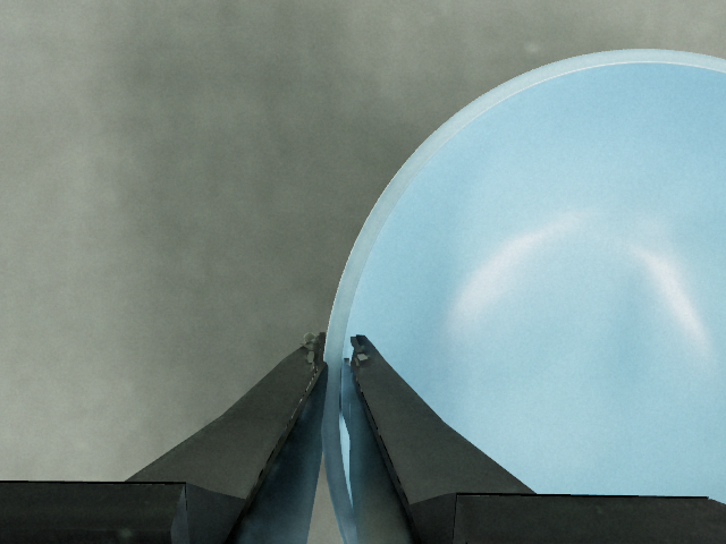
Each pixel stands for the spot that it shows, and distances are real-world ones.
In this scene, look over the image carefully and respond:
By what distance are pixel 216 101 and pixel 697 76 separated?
0.461ft

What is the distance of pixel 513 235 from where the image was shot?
18.0 cm

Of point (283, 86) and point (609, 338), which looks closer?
point (609, 338)

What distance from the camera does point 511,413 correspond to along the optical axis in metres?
0.18

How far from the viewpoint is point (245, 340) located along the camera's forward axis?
0.720 feet

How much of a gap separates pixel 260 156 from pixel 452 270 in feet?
0.27

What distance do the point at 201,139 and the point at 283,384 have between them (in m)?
0.14

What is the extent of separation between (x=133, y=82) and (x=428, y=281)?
4.67 inches

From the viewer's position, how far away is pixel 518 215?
178 mm

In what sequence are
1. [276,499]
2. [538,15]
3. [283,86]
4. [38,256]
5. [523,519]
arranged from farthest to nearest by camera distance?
[538,15], [283,86], [38,256], [276,499], [523,519]

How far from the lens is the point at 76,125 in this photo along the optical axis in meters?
0.22

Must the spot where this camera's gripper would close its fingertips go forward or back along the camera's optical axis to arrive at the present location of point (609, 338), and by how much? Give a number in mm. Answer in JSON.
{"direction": "forward", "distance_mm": 51}

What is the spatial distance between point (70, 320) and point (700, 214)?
171 mm

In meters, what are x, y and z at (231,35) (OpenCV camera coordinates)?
(-0.042, -0.076, 0.233)

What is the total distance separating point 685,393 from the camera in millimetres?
186

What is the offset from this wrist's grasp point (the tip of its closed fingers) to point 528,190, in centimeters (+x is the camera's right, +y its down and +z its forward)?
(4.4, -3.6, 3.8)

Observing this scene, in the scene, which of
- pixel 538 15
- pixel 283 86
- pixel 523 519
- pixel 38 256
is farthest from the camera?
pixel 538 15

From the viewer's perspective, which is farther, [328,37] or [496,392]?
[328,37]

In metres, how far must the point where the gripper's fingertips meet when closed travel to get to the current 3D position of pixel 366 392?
0.03

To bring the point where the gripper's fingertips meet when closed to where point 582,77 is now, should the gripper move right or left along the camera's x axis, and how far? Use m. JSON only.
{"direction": "right", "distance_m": 0.047}

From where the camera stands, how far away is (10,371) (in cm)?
20.6

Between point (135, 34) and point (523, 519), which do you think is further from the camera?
point (135, 34)

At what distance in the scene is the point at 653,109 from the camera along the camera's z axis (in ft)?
0.51

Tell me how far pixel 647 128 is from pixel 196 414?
14.2 cm

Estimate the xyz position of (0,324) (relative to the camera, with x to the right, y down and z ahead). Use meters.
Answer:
(-0.104, 0.015, 0.208)

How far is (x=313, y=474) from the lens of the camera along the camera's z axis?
11.6 cm

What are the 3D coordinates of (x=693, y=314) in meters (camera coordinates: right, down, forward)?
(0.083, 0.011, 0.187)
